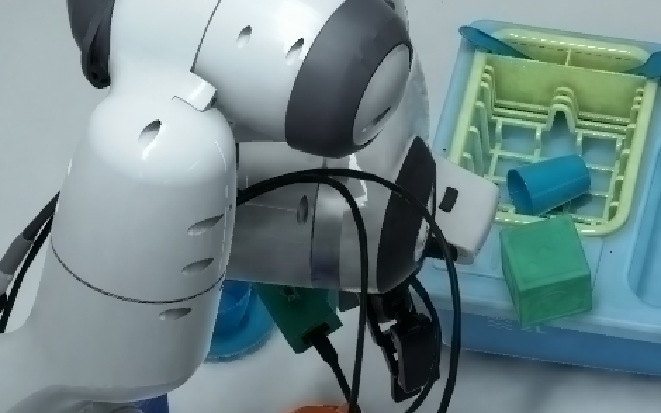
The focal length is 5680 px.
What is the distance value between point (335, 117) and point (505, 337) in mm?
829

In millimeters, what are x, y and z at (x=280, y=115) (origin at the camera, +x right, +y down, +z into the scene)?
(-30, -55, 3416)

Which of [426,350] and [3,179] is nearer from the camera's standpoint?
[426,350]

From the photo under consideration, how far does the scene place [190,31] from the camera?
3.416 metres

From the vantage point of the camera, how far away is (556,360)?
4.222 meters

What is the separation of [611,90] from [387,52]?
886 mm

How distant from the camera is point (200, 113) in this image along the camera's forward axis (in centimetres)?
341.4

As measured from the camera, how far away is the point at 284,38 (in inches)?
133.90

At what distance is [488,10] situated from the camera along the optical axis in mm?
4440

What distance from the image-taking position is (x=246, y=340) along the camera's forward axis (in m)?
4.250

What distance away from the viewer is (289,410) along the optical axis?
13.825ft

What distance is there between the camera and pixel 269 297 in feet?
12.876

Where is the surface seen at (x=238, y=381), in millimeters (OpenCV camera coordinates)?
(-69, 130, 4232)

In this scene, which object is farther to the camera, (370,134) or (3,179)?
(3,179)

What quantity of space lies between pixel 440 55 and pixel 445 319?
0.965 ft

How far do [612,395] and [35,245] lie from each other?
0.762 meters
